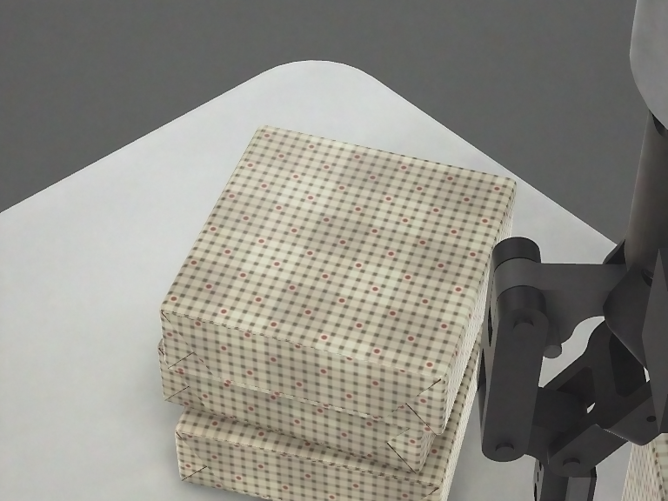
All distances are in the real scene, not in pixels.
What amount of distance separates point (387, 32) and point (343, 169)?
4.966 ft

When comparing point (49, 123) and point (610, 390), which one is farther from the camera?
point (49, 123)

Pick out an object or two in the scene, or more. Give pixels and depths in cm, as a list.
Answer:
- beige plaid box [302, 219]: 56.9 cm

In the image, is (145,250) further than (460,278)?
Yes

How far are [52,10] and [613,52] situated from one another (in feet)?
2.44

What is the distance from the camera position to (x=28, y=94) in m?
1.99

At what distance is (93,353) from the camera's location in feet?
2.13

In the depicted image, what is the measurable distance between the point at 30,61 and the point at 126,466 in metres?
1.50

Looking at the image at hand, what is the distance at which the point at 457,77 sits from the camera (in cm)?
201.1

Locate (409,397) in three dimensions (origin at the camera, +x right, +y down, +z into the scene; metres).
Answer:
(0.025, 0.049, 0.527)

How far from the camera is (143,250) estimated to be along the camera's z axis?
692mm

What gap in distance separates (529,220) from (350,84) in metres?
0.12

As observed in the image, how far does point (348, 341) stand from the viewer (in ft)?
1.73

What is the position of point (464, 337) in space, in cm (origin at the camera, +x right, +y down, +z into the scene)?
(4.4, 2.9, 53.7)

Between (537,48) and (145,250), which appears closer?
(145,250)

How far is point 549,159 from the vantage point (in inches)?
74.78

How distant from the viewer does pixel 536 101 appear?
1.98 metres

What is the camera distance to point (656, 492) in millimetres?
469
